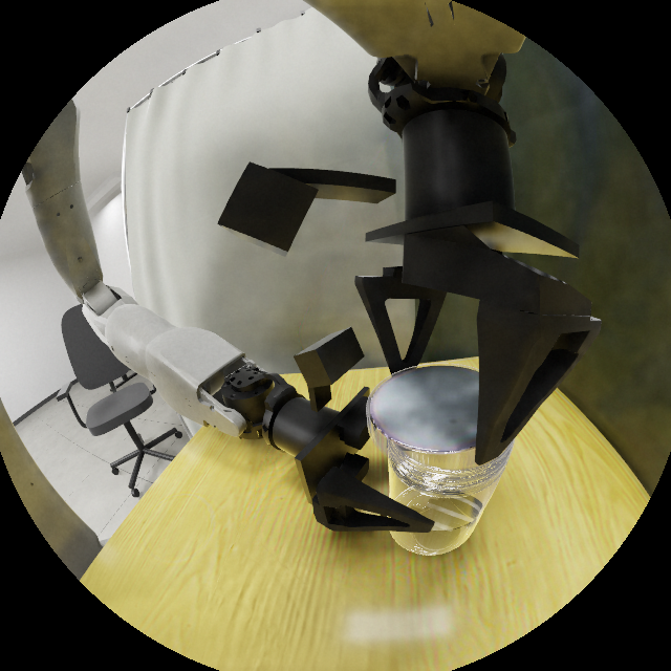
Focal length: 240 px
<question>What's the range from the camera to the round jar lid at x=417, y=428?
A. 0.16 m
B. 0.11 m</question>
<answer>B</answer>
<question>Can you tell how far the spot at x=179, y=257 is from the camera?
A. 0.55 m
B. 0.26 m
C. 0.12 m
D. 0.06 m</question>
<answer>A</answer>
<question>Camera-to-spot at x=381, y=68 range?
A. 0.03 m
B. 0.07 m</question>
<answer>B</answer>
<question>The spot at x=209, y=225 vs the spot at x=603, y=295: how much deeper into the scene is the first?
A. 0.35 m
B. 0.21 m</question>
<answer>A</answer>
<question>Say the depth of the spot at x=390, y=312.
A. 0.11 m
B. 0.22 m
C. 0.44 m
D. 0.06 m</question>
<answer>C</answer>
